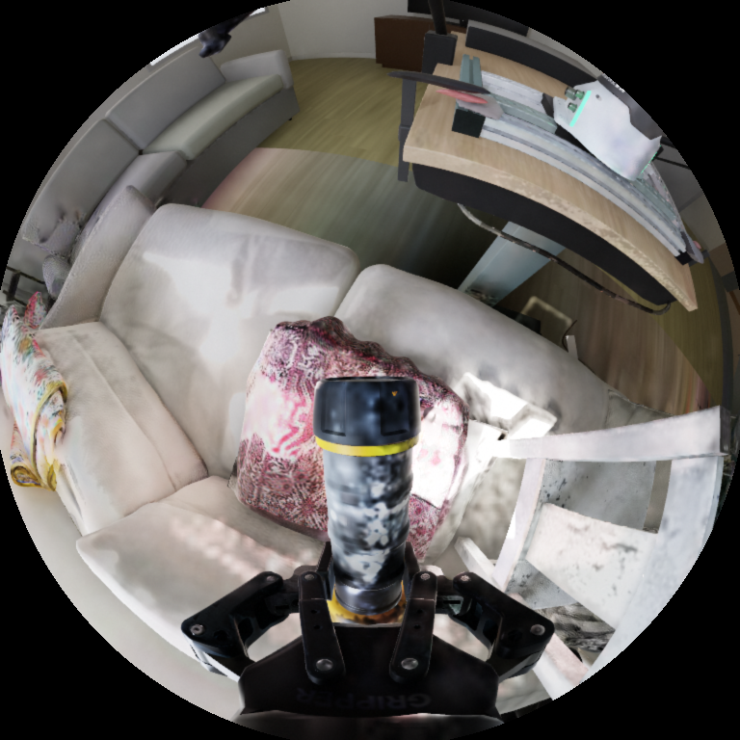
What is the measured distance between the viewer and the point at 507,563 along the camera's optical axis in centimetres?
26.4

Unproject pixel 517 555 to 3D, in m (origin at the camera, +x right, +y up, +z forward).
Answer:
(0.197, -0.247, 0.245)

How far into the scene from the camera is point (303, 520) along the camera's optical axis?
407 mm

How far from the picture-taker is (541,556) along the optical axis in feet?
0.692

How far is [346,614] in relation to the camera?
0.106 meters

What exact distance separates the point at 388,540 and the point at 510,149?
17.18 inches

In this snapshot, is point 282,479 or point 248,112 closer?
point 282,479

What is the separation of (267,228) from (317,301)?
274mm

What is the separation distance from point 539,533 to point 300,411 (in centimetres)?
38.4

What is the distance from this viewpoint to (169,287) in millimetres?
604

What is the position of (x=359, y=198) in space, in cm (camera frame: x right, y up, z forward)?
(-5.1, 86.6, 111.6)

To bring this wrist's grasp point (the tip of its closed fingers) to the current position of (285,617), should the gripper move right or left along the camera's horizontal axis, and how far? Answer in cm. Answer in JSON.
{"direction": "left", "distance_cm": 4.0}

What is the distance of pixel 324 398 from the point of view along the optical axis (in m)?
0.107

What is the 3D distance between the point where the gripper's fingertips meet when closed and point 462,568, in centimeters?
54.8

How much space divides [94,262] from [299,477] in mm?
1108

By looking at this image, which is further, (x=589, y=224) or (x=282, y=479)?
(x=282, y=479)

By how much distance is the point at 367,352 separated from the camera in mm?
440

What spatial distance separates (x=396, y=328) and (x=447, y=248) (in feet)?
2.560

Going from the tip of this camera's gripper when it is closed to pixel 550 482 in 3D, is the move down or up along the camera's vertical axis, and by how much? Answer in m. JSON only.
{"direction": "down", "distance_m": 0.031}

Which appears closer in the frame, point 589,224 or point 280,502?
point 589,224

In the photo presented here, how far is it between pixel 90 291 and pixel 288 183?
1.144 meters

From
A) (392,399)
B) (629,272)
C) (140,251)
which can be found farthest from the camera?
(140,251)

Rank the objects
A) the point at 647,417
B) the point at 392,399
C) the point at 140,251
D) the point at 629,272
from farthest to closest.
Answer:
the point at 140,251
the point at 647,417
the point at 629,272
the point at 392,399

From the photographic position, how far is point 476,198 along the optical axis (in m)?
0.313

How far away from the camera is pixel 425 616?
0.064m

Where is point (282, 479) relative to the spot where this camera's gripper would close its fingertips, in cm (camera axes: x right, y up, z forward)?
(-14.5, -6.6, 25.4)

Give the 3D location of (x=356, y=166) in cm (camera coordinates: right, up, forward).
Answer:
(-7.8, 114.1, 114.8)
